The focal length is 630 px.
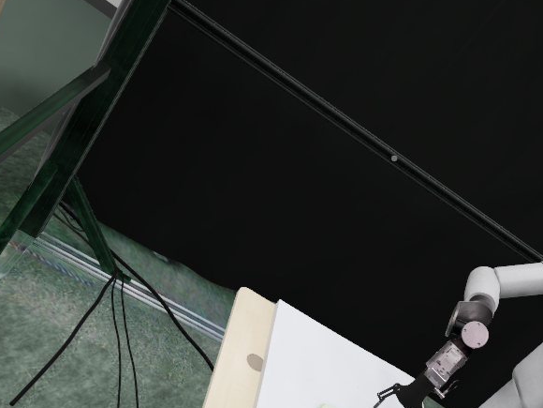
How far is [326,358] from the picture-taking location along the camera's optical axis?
5.170 feet

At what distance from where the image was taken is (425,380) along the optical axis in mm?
1315

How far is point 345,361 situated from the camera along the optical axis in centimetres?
161.4

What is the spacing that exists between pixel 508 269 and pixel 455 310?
1.107 ft

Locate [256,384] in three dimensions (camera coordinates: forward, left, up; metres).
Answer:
(1.395, 0.035, -0.402)

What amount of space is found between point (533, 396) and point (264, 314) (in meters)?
0.69

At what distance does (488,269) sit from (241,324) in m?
0.66

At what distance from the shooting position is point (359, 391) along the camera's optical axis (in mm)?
1547

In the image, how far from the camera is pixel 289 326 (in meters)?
1.59

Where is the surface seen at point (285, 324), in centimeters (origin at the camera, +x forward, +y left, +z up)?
(159.0, -3.4, -30.5)

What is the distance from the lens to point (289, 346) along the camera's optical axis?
1.53 metres

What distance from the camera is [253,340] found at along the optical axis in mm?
1508

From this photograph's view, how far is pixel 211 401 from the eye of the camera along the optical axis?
1282 mm

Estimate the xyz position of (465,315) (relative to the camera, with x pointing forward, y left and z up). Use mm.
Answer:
(1384, -442, -254)

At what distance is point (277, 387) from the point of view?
139.1cm
